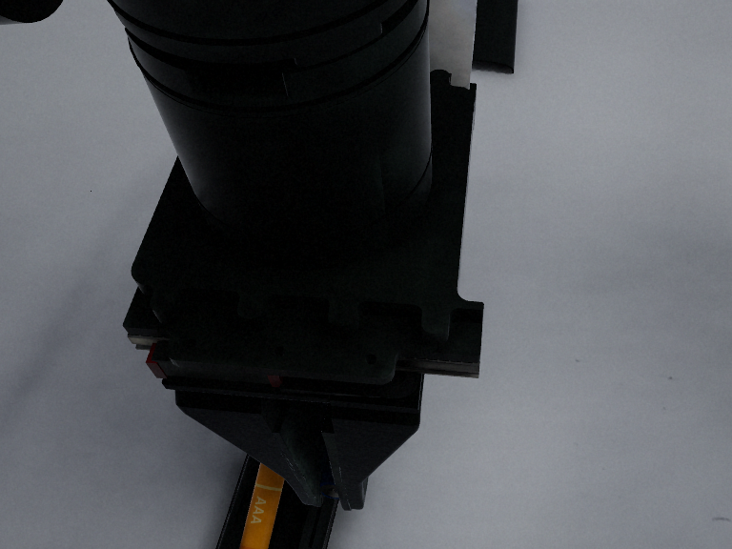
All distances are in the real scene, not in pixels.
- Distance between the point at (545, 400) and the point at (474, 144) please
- 14.6 cm
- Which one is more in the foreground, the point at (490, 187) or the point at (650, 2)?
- the point at (490, 187)
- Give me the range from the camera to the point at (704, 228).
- 34.5 cm
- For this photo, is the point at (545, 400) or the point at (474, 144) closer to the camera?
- the point at (545, 400)
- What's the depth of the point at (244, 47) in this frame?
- 11.0 cm
